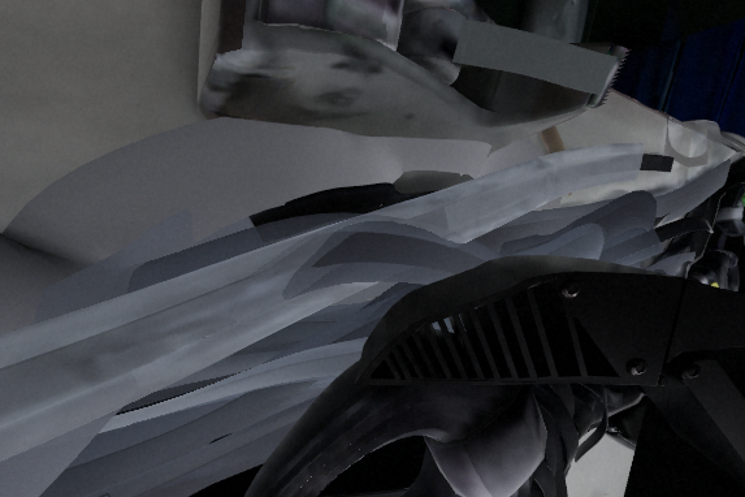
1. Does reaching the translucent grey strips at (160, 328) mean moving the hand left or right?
left
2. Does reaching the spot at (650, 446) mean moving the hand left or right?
right
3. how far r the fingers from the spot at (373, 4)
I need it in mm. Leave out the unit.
167
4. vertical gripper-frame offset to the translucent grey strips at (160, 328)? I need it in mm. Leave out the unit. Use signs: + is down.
-29
